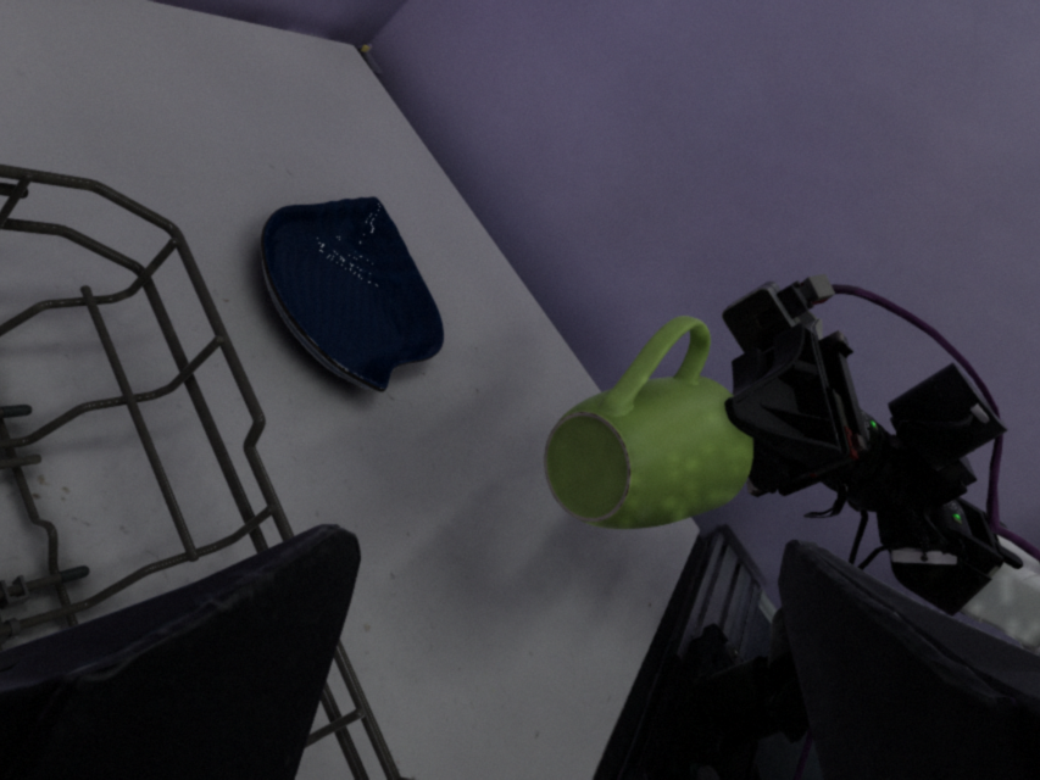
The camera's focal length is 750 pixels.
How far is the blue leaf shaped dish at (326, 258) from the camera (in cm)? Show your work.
Actual span ~ 15.4 cm
Edge pixels: (304, 204), (391, 374)
Span in pixels = sqrt((391 - 304)**2 + (374 - 204)**2) = 191 px
Distance from the camera = focal length * actual span / span in pixels = 750 * 15.4 / 191 = 60.5 cm
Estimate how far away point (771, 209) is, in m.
0.82
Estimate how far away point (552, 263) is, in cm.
92.7
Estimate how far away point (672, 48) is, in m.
0.80
